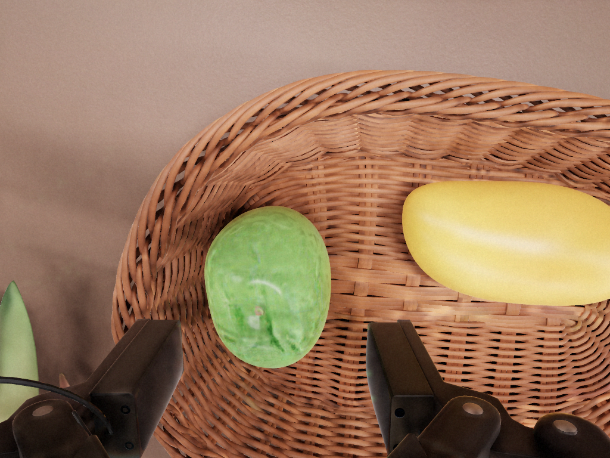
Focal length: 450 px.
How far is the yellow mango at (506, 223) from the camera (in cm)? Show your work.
Real span ≈ 6.1 cm
Endpoints: (505, 302), (507, 181)
Span in pixels = sqrt((507 - 505)^2 + (302 - 181)^2) = 121 px
Depth = focal length * real span / span in pixels = 450 * 6.1 / 121 = 22.7 cm
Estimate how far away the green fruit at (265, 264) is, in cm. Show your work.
Real span ≈ 7.7 cm
Endpoints: (258, 208), (280, 367)
Span in pixels = sqrt((280 - 258)^2 + (367 - 208)^2) = 161 px
Depth = focal length * real span / span in pixels = 450 * 7.7 / 161 = 21.5 cm
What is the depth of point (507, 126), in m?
0.20
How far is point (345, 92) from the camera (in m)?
0.26
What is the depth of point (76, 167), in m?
0.27
